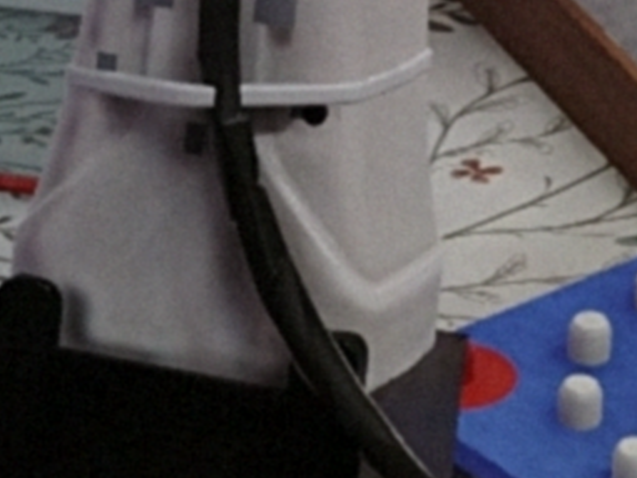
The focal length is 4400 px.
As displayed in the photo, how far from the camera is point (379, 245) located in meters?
0.70

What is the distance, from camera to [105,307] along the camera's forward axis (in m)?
0.71

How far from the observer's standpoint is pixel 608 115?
3.608 ft

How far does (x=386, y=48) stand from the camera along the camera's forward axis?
0.71m

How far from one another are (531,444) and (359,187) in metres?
0.25

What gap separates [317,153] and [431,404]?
0.196 ft

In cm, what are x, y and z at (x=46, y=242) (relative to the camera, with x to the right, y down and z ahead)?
(-4.4, 0.1, 70.8)

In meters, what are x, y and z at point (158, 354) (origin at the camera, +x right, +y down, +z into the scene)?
(-0.026, 0.019, 0.706)

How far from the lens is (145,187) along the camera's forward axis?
2.300ft

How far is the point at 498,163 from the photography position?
110.6cm

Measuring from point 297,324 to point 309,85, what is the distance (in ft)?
0.12

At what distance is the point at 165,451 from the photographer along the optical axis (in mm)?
704

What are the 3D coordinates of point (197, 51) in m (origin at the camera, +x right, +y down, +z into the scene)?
(-0.019, -0.029, 0.689)

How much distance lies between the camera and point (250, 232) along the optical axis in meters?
0.69

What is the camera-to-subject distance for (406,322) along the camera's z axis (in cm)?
71.7

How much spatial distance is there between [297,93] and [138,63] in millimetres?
28
